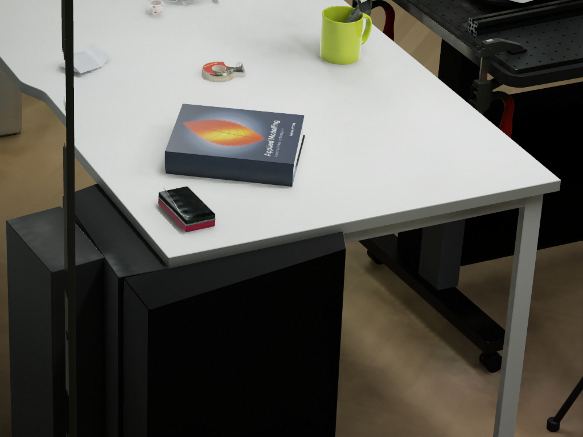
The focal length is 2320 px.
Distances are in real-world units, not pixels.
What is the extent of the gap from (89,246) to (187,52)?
2.573 ft

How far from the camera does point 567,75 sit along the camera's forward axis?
4.67 meters

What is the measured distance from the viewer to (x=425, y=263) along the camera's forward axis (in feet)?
17.08

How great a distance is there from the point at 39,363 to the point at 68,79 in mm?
1040

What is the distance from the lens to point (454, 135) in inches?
175.94

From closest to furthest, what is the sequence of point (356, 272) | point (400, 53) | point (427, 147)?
1. point (427, 147)
2. point (400, 53)
3. point (356, 272)

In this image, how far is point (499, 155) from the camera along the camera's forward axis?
440.6cm

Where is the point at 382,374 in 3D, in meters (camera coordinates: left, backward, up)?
(-0.197, -5.053, -0.339)

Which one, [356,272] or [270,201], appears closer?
[270,201]

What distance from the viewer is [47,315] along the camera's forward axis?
4.04 metres

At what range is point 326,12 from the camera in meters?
4.72

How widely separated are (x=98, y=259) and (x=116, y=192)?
21.2 cm

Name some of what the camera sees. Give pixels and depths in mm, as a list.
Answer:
- green mug (336, 40): 4688 mm
- dark blue thick book (250, 140): 4307 mm
- folded paper (94, 61): 4648 mm

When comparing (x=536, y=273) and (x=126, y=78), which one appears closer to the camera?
(x=126, y=78)

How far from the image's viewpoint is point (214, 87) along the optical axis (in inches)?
180.92

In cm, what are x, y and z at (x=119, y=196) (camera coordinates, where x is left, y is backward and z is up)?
(31.0, -418.7, 4.1)

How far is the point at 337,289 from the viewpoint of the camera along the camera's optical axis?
4.12 meters

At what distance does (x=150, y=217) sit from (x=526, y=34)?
3.436 feet
